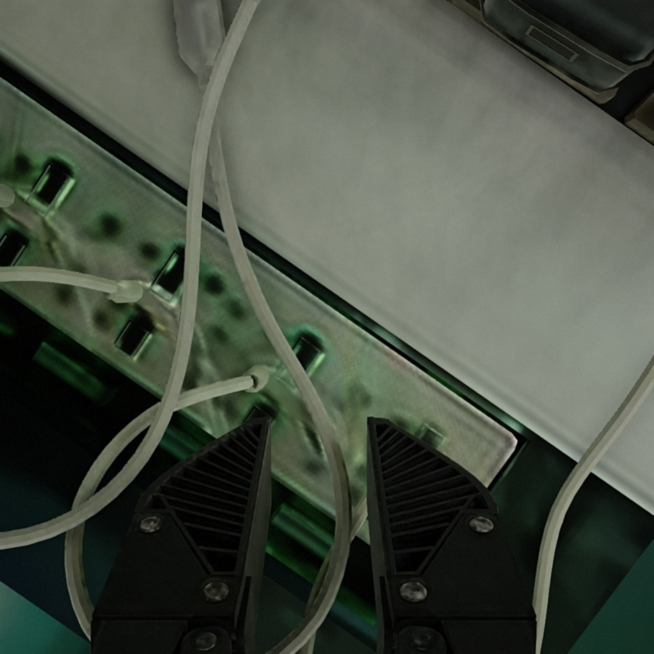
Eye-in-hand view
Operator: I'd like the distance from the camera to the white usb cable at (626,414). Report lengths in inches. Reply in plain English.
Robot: Looking through the camera, the white usb cable at (626,414) is about 7.1 in away.
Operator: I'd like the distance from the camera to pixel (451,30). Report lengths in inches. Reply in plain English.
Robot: Looking through the camera, pixel (451,30) is about 8.7 in away.
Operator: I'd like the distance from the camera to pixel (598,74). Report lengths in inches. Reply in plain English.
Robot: Looking through the camera, pixel (598,74) is about 7.0 in away.
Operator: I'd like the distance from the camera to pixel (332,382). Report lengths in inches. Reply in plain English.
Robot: Looking through the camera, pixel (332,382) is about 9.2 in away.
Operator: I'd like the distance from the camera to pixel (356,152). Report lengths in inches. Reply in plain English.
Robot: Looking through the camera, pixel (356,152) is about 8.8 in away.
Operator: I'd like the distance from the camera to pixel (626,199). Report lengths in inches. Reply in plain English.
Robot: Looking through the camera, pixel (626,199) is about 8.7 in away.
